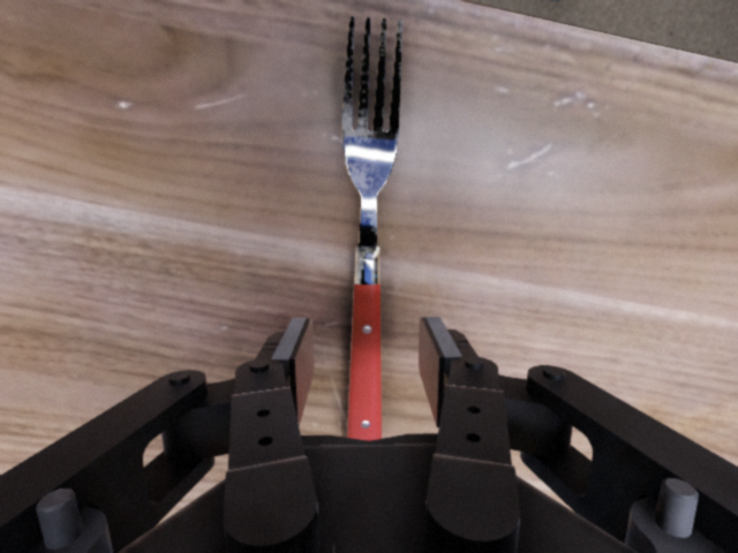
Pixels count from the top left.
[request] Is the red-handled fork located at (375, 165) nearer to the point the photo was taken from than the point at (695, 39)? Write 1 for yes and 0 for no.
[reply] 1
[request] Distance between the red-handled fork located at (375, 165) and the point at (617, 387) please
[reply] Around 166 mm.
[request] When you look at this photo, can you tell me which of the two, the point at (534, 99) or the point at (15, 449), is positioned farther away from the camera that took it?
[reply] That would be the point at (15, 449).
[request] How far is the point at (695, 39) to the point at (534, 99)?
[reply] 1142 mm
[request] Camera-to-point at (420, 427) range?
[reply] Its depth is about 222 mm.
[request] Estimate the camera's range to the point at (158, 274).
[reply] The depth is 199 mm.
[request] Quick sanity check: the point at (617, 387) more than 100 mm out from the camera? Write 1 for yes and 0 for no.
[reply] 1
